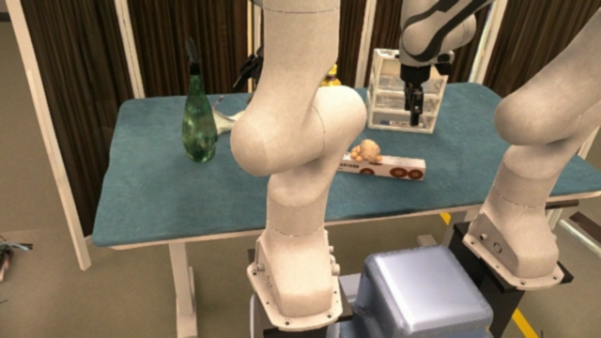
I'd like the real length of the green spray bottle seen at <198, 134>, please. Measure in inches.

9.6

Would you say the green spray bottle seen at <198, 134> is wider than 6 inches? Reply YES or NO.

NO.

I'd like the distance from the camera to the green spray bottle seen at <198, 134>. Measure in inches.

45.7

depth of the beige plush keychain seen at <367, 150>
Measure in inches.

46.5

In the actual world, the green spray bottle seen at <198, 134> is how far from the beige plush keychain seen at <367, 150> (inches)?

17.8

